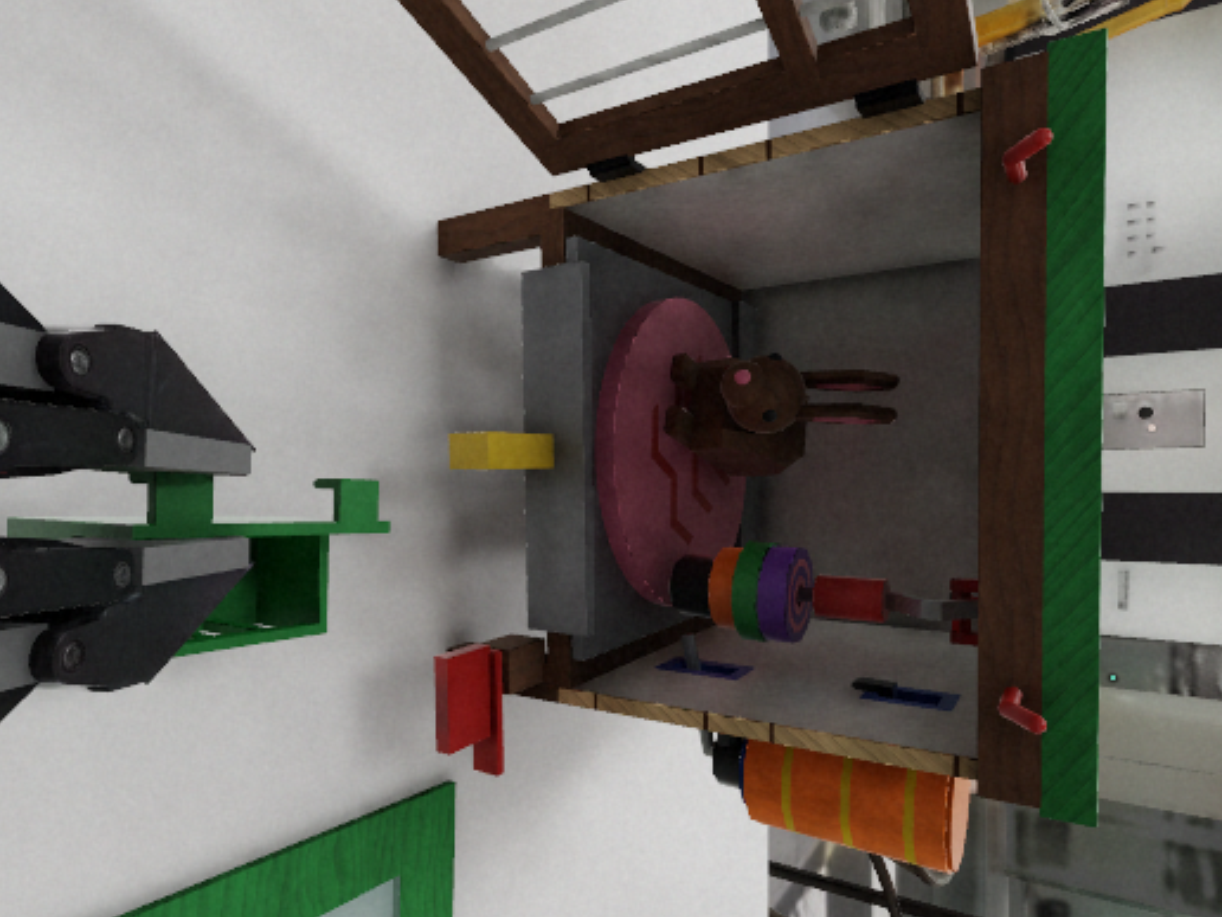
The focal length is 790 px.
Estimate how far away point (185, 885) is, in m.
0.23
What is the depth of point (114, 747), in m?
0.21
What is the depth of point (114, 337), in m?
0.12
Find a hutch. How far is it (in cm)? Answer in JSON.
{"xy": [927, 240], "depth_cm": 33.0}
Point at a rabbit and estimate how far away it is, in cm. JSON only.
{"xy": [730, 425], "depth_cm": 31.0}
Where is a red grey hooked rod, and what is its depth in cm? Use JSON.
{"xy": [872, 591], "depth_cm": 26.6}
